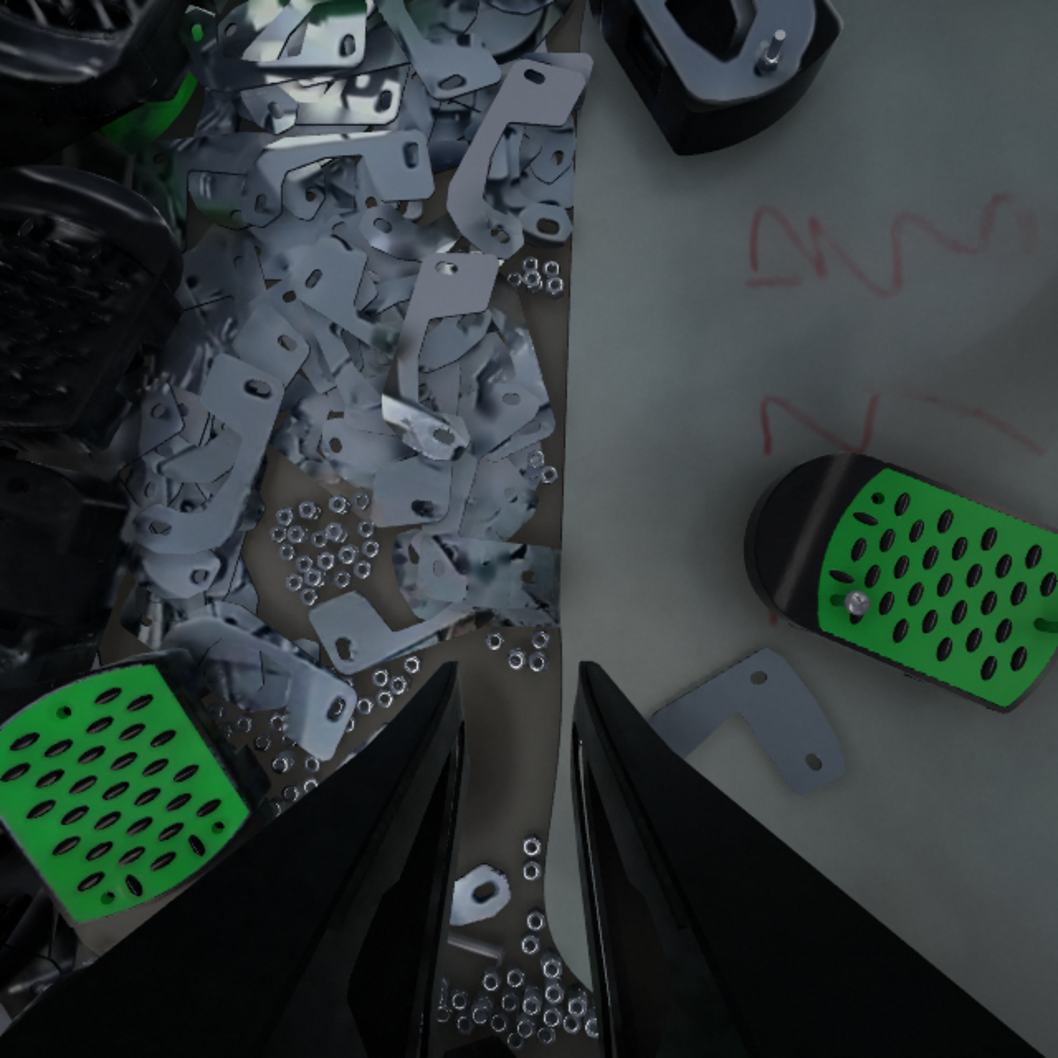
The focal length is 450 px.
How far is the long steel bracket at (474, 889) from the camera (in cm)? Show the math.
Actual span ≈ 1.8 cm
Endpoints: (470, 871), (483, 918)
Span in the image = sqrt((483 - 470)^2 + (918 - 871)^2) = 49 px
Distance from the camera = focal length * actual span / span in the image = 450 * 1.8 / 49 = 16.5 cm
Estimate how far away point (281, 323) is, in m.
0.188
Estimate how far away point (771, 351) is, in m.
0.183
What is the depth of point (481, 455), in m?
0.179
